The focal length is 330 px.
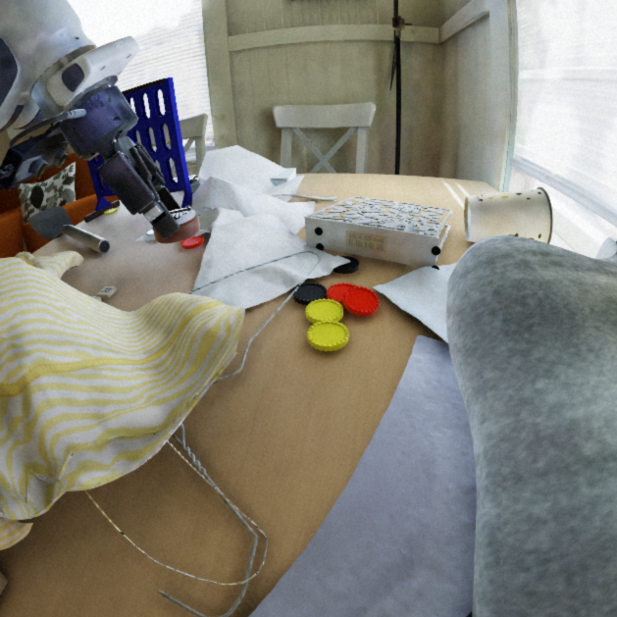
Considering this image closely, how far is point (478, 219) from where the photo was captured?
1.188 feet

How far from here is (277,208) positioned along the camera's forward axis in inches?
18.65

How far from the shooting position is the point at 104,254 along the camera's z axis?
0.43 m

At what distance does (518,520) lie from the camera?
87mm

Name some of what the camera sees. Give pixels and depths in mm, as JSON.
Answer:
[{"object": "yellow striped cloth", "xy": [25, 418], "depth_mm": 114}, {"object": "chair", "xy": [282, 119], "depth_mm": 1190}, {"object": "red disc", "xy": [363, 301], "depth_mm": 288}, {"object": "white floral box", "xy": [367, 241], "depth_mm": 357}]

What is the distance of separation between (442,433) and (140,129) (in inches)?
24.32

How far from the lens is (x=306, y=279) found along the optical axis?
340 millimetres

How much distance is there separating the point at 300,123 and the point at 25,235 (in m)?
1.19

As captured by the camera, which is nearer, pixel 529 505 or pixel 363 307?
pixel 529 505

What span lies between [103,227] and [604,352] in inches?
27.82

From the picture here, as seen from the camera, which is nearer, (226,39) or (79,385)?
(79,385)

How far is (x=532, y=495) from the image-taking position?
0.297 feet

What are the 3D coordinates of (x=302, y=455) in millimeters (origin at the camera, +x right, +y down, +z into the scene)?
(-3, 84, 178)

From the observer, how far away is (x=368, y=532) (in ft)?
0.45

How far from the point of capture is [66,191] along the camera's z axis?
1292 millimetres

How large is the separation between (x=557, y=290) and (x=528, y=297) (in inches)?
0.76

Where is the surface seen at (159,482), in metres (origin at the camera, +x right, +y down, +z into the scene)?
(-0.084, 0.100, 0.160)

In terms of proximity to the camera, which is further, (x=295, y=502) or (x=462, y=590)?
(x=295, y=502)
